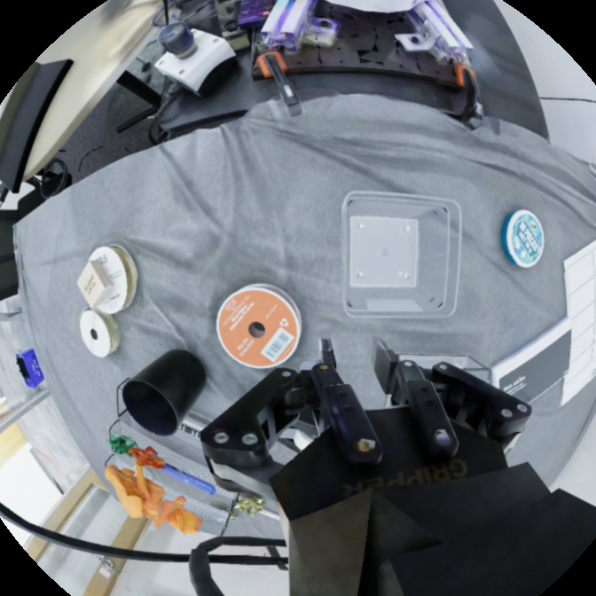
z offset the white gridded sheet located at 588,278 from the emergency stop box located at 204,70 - 3.2 cm
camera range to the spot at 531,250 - 23.5 cm
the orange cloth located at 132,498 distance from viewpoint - 26.0 cm
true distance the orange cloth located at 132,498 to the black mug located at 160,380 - 26.6 cm
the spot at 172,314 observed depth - 32.1 cm
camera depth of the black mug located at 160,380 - 24.3 cm
